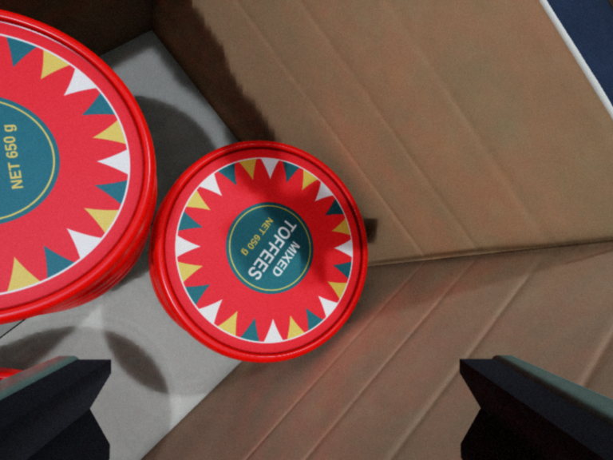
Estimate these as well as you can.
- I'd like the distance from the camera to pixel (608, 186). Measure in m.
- 0.274 meters.
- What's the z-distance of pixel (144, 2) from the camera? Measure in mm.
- 538 millimeters.
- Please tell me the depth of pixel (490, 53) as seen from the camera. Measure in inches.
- 10.8 inches.
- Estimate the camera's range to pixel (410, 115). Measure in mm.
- 356 millimeters.
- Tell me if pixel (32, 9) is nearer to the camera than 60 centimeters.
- Yes.
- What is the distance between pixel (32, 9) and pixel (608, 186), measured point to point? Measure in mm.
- 559 millimeters.
